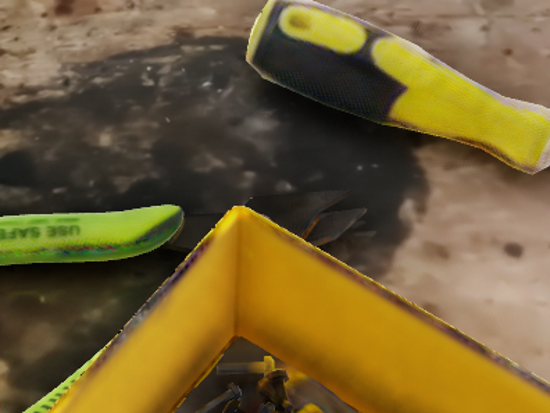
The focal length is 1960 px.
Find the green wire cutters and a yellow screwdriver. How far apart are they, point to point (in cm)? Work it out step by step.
Green wire cutters: pixel (43, 239), depth ≈ 49.1 cm
Yellow screwdriver: pixel (359, 49), depth ≈ 51.1 cm
Difference across the image ≈ 9.7 cm
Depth difference = 51.1 - 49.1 = 2.0 cm
Distance = sqrt(difference across the image^2 + depth difference^2) = sqrt(9.7^2 + 2.0^2) = 9.9 cm
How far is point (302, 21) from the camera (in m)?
0.515
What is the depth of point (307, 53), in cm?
51.4
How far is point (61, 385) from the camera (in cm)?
47.0
